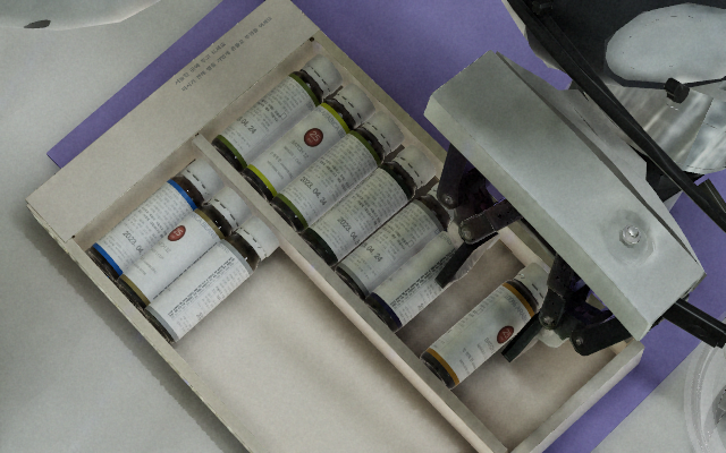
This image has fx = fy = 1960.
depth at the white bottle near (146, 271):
102.1 cm
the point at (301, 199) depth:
103.0 cm
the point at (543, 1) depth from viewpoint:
71.2 cm
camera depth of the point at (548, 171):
80.9 cm
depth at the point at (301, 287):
103.8 cm
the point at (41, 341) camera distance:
104.0 cm
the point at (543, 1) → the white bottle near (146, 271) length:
37.2 cm
